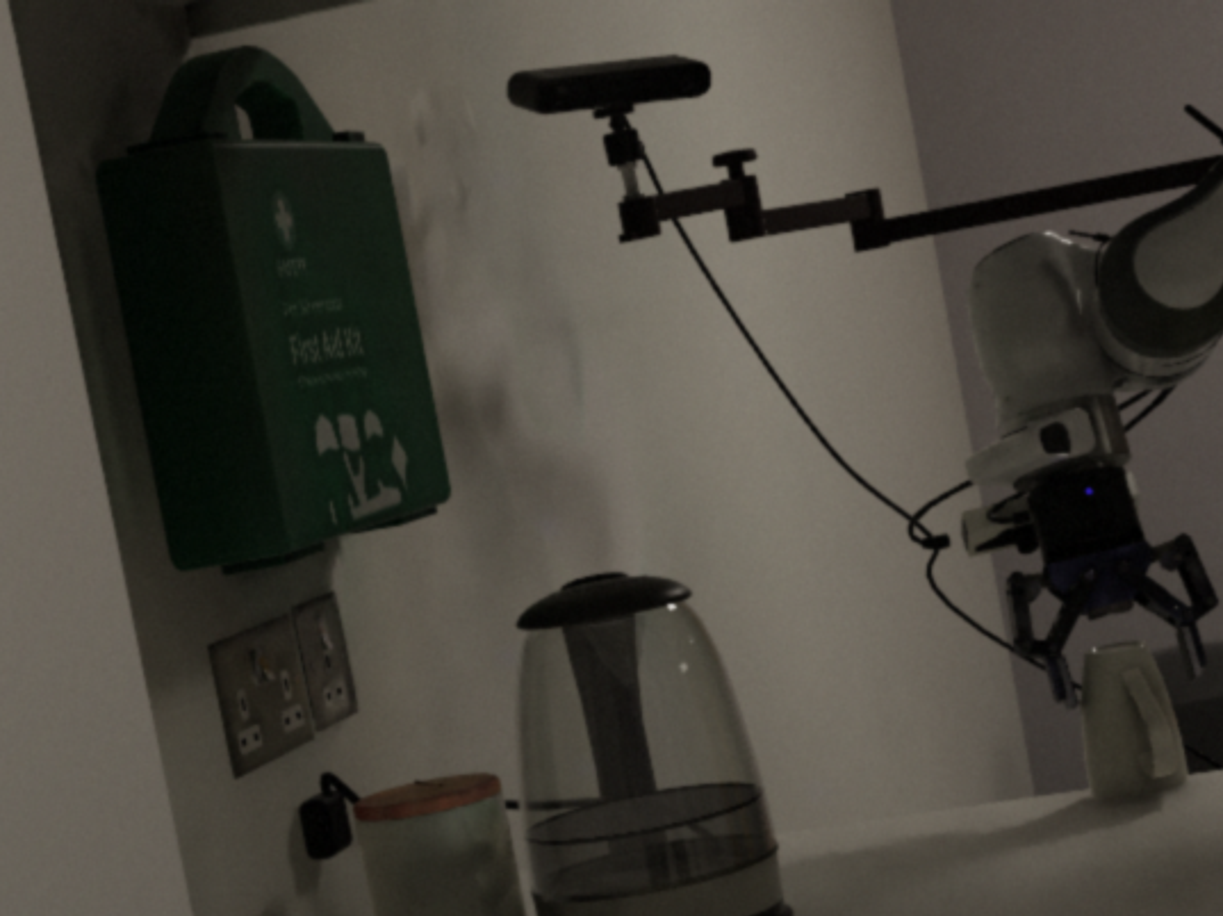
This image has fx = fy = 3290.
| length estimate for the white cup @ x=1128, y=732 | 11 centimetres |
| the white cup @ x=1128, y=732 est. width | 6 centimetres |
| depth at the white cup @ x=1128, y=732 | 232 centimetres |
